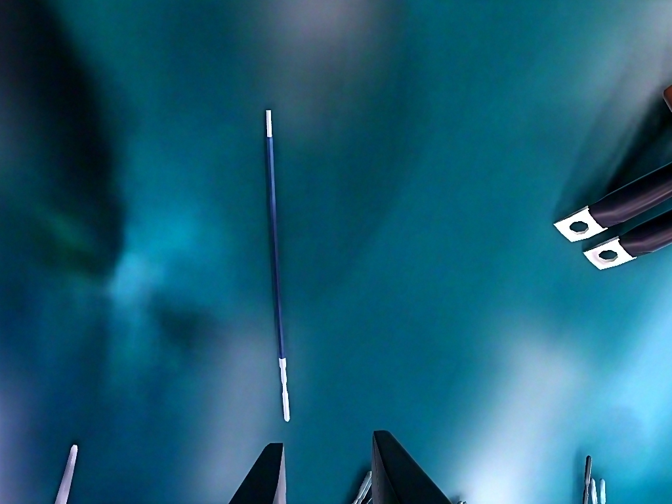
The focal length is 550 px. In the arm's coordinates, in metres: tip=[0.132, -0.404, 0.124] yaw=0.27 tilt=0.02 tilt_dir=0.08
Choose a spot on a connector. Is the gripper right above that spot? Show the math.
Connector: at (642, 192)
Spot straight below the gripper: (318, 315)
Offset right in the image ≈ 0.079 m
Offset up in the image ≈ 0.039 m
Image right, in the arm's axes = (cos(yaw), sin(yaw)) = (cos(0.27), sin(0.27)) = (0.964, 0.267)
Image up, in the arm's axes = (-sin(yaw), cos(yaw)) = (-0.267, 0.964)
Move = offset right × image right + offset up × image up = 0.079 × (0.964, 0.267) + 0.039 × (-0.267, 0.964) = (0.066, 0.059) m
Target = tip + move = (0.132, -0.404) + (0.066, 0.059) = (0.198, -0.345) m
Distance to move = √(0.066² + 0.059²) = 0.089 m
Lined up (within 0.02 m)? 0.089 ≥ 0.02, so no
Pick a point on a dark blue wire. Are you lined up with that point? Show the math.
Dark blue wire: at (273, 233)
Spot straight below the gripper: (318, 315)
Offset right in the image ≈ -0.011 m
Offset up in the image ≈ 0.026 m
Image right, in the arm's axes = (cos(yaw), sin(yaw)) = (cos(0.27), sin(0.27)) = (0.964, 0.267)
Image up, in the arm's axes = (-sin(yaw), cos(yaw)) = (-0.267, 0.964)
Move = offset right × image right + offset up × image up = -0.011 × (0.964, 0.267) + 0.026 × (-0.267, 0.964) = (-0.018, 0.022) m
Target = tip + move = (0.132, -0.404) + (-0.018, 0.022) = (0.114, -0.382) m
Distance to move = √((-0.018)² + 0.022²) = 0.028 m
Lined up (within 0.02 m)? 0.028 ≥ 0.02, so no
